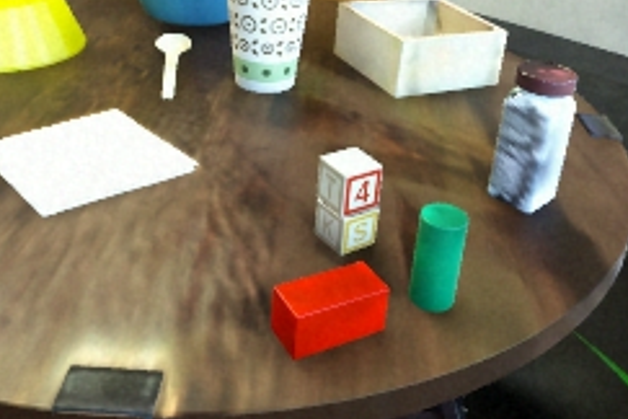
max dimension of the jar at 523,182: 0.090 m
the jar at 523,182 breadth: 0.051 m
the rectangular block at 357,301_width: 0.040 m
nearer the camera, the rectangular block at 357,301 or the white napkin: the rectangular block
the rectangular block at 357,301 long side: 0.068 m
